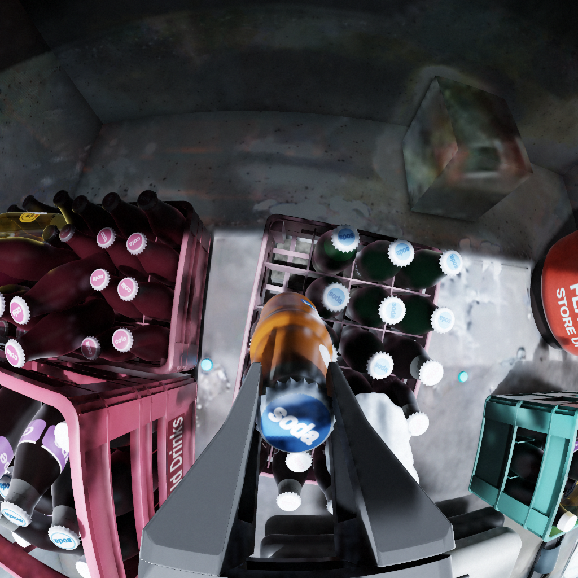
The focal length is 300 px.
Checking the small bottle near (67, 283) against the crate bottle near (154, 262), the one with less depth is the small bottle.
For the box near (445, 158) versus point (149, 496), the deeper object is the box near (445, 158).
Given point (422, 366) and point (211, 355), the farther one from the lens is point (211, 355).
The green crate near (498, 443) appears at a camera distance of 43 cm.
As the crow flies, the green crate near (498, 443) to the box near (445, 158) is 54 cm.
